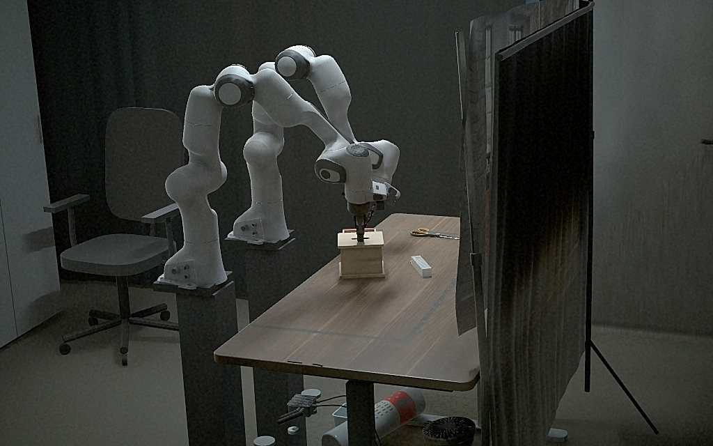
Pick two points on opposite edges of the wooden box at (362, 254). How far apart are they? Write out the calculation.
True span ≈ 13.5 cm
Endpoints: (340, 255), (382, 254)
Apparent span = √((382 − 340)² + (255 − 254)²) = 42 px
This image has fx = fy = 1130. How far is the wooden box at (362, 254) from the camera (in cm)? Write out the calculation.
Depth = focal length × true span ÷ apparent span = 1130 × 13.5 ÷ 42 = 363.2 cm
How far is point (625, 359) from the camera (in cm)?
512.8
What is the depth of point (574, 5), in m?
4.136
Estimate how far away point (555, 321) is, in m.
3.695
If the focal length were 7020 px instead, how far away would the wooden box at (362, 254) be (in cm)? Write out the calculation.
Depth = focal length × true span ÷ apparent span = 7020 × 13.5 ÷ 42 = 2256.4 cm
